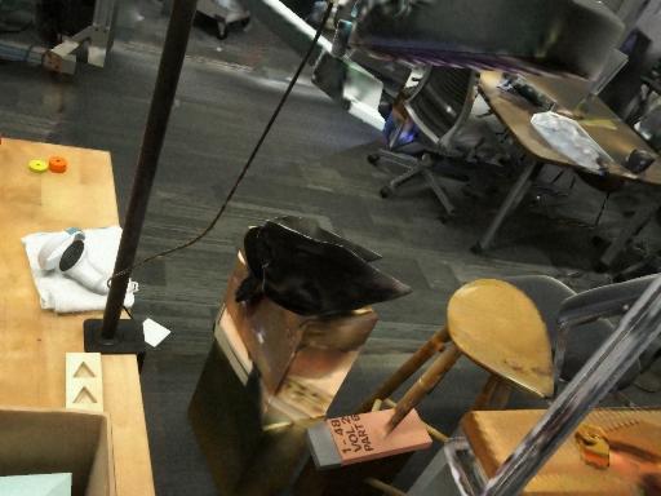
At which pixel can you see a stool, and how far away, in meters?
(519,350), 1.657 meters

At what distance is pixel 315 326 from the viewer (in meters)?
1.404

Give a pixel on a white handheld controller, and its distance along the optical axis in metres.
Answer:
(78, 261), 1.106 metres

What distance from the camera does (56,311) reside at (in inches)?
41.53

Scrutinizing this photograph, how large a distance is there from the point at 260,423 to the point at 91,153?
0.785 metres

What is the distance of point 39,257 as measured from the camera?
1076mm

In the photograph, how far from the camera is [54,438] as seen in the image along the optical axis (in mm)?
608

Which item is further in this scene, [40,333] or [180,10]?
[40,333]

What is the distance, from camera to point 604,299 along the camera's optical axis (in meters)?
1.745

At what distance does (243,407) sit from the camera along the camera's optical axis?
5.536 ft

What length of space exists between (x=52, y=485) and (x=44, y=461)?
0.146 feet

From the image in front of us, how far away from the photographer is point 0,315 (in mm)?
1021

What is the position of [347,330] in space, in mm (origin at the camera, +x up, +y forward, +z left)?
(-195, 1472, -41)

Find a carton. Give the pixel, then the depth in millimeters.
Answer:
[212,408], 1854 millimeters

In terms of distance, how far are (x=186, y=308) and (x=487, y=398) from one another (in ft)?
3.807

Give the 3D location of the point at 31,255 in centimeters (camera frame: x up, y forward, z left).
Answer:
(-1.3, 113.6, 54.8)

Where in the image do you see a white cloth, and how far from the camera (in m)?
[57, 289], 1.086 m

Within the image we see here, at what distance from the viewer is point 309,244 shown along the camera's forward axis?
1428mm

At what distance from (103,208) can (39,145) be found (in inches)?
9.79

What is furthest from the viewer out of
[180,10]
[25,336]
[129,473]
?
[25,336]

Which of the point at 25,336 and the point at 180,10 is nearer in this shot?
the point at 180,10
